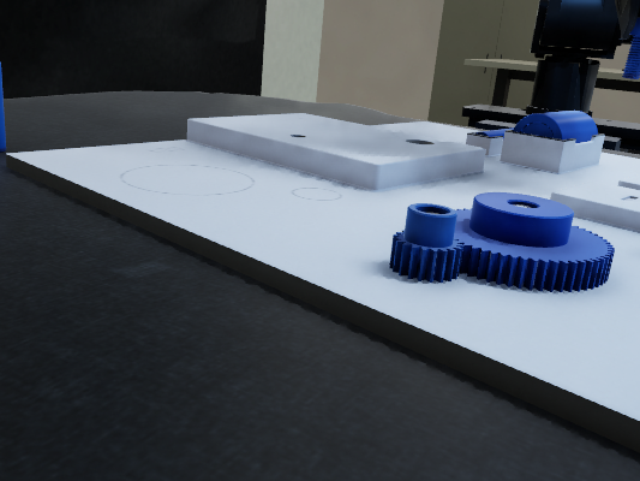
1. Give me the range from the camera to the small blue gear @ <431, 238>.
About 203 millimeters
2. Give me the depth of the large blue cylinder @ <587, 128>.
About 428 millimeters
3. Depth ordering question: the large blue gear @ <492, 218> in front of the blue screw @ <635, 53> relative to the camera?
Yes
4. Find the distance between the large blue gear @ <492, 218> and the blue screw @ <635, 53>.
About 165 millimeters
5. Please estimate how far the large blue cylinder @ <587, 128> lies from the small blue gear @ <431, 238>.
About 274 millimeters
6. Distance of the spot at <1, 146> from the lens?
About 362 millimeters
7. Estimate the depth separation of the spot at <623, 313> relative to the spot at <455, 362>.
About 29 millimeters
